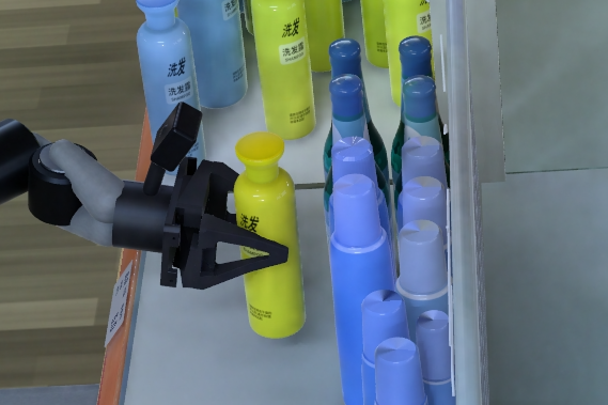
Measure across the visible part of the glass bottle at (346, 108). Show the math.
Actual size ≈ 2.5 cm
Opposite edges: (332, 110), (363, 107)
Apparent size = sqrt((363 - 332)^2 + (110 - 107)^2) = 31 px
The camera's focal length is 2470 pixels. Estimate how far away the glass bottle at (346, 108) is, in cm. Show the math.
Distance from the camera = focal length * actual size / apparent size = 2470 * 2.5 / 31 = 199.2 cm
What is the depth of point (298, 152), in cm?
238.3
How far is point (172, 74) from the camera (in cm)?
229.8
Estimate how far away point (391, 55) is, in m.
2.396
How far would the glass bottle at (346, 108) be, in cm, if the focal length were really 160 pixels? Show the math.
Distance from the camera = focal length * actual size / apparent size = 160 * 2.5 / 31 = 12.9 cm
